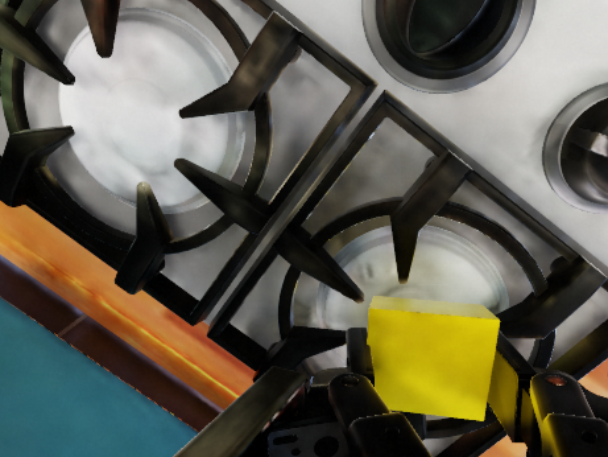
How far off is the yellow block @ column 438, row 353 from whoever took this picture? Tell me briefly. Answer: Maybe 13.9 cm.
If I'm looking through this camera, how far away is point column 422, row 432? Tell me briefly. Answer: Depth: 19.1 cm.
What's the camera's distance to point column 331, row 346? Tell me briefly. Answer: Looks like 18.8 cm.
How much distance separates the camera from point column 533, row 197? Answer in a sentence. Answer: I'd estimate 16.9 cm.
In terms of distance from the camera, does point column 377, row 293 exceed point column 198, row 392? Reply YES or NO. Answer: NO
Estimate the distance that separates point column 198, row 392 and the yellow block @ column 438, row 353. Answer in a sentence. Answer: They're about 17.1 cm apart.
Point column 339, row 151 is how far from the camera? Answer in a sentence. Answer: I'd say 17.6 cm.
